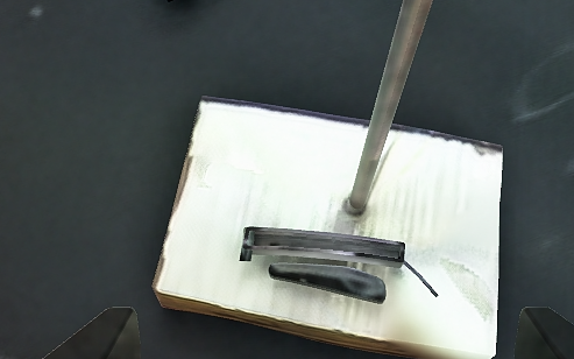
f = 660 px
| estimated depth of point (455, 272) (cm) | 19.5 |
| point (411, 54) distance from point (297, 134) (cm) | 9.2 |
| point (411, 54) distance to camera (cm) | 12.7 |
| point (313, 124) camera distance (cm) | 21.8 |
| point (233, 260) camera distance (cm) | 19.8 |
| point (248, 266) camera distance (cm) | 19.7 |
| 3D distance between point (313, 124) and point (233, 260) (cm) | 5.3 |
